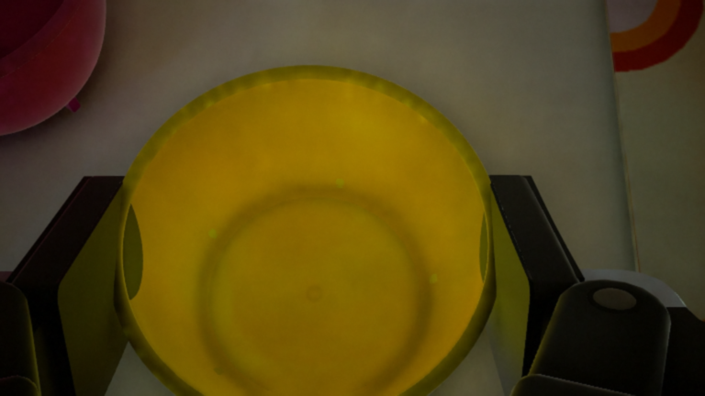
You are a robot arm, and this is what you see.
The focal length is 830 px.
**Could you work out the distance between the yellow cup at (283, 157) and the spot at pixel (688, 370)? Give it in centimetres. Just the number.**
8.7

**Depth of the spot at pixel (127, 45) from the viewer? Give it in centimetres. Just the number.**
18.8

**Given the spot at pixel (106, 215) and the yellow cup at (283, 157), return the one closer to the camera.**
spot at pixel (106, 215)

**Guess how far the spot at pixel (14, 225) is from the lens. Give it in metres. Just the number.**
0.172

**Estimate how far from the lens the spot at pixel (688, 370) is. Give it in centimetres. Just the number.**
8.6

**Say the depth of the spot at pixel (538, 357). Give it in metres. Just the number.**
0.081

